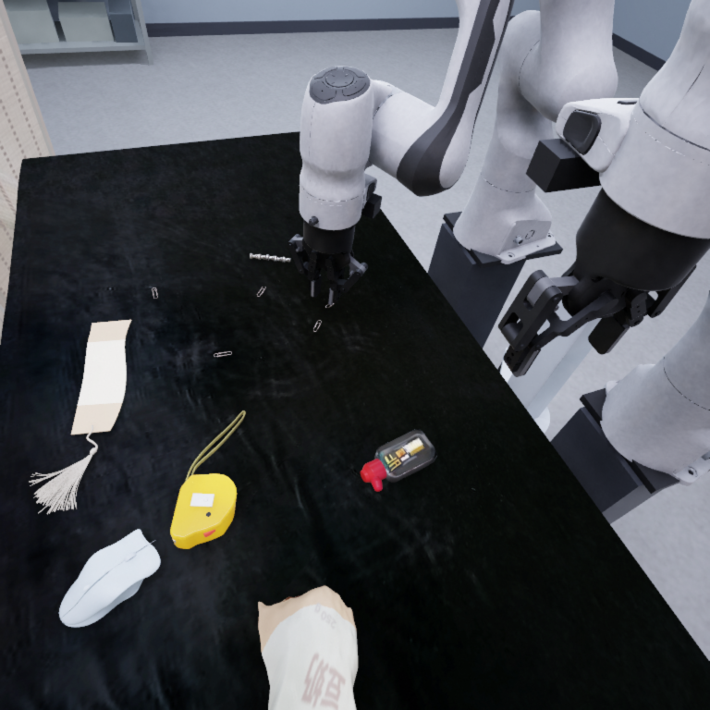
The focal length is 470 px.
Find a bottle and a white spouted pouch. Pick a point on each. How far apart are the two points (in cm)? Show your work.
Bottle: pixel (410, 456), depth ≈ 64.4 cm
White spouted pouch: pixel (312, 632), depth ≈ 50.2 cm
Gap across the image ≈ 19.9 cm
Depth gap = 64.4 - 50.2 = 14.2 cm
Total distance = √(gap across the image² + depth gap²) = √(19.9² + 14.2²) = 24.4 cm
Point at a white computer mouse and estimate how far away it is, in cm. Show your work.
Pixel: (107, 588)
Edge pixels: (90, 558), (121, 601)
Size in pixels = √((121 - 90)² + (601 - 558)²) = 53 px
Actual size ≈ 5.9 cm
Depth = focal length · actual size / size in pixels = 470 · 5.9 / 53 = 52.3 cm
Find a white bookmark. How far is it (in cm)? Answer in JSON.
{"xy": [99, 359], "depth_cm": 72.1}
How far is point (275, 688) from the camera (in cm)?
47.9
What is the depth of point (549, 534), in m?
0.63
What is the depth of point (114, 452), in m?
0.64
